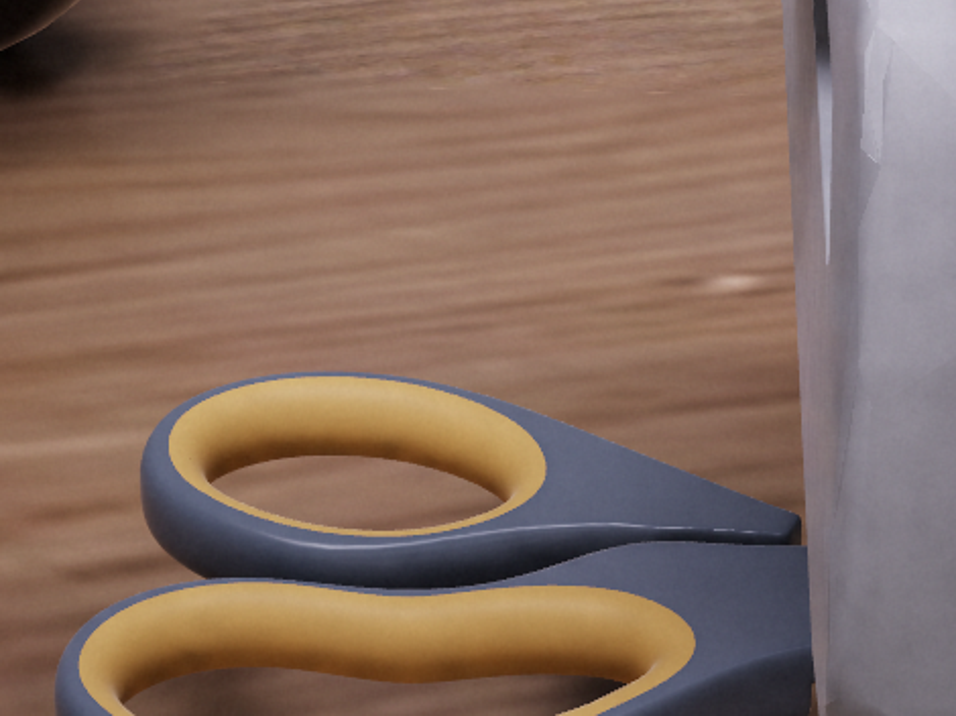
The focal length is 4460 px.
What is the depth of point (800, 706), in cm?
48.8
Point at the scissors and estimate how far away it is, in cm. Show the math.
Position in the image: (580, 501)
Edges: (157, 543), (800, 543)
Apparent size = 800 - 157 = 643 px
Physical size: about 7.4 cm
Depth = focal length * physical size / apparent size = 4460 * 7.4 / 643 = 51.3 cm
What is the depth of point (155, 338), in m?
0.614
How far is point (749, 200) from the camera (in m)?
0.654
